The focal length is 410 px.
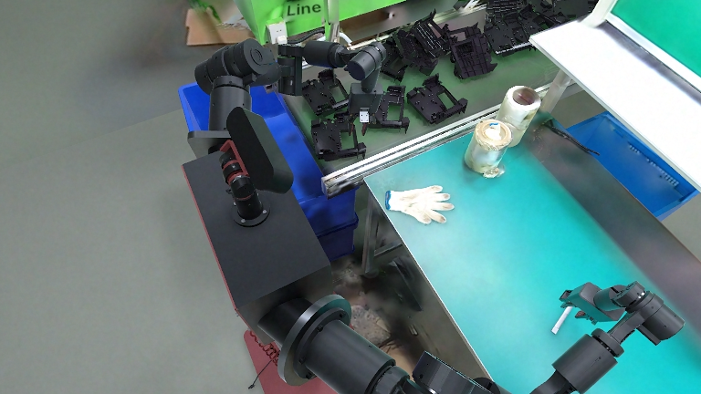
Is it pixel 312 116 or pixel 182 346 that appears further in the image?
pixel 182 346

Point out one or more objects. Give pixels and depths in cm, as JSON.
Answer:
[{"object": "wrapped film roll", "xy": [485, 157], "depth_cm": 137.8}, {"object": "white work glove", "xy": [422, 202], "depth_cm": 137.9}]

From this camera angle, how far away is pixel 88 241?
217.2 cm

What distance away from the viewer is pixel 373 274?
6.867 feet

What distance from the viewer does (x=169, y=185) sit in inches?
92.91

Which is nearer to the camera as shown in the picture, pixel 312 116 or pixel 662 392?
pixel 662 392

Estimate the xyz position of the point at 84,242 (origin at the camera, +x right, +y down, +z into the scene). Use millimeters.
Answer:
(-1403, 238, 2169)

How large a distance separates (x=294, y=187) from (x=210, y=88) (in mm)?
977

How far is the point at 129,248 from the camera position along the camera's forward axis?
2.153 metres

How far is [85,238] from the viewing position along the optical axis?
2.180m

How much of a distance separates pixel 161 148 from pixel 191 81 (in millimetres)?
579

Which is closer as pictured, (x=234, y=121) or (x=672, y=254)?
(x=234, y=121)

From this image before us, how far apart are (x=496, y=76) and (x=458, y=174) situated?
0.524m

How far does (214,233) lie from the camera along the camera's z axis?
709 mm

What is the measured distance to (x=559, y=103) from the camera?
2.730 meters

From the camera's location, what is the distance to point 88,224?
2.223m

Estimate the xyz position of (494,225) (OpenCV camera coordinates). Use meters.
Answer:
(0.470, 0.094, 1.345)

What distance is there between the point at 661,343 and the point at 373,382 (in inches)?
39.68
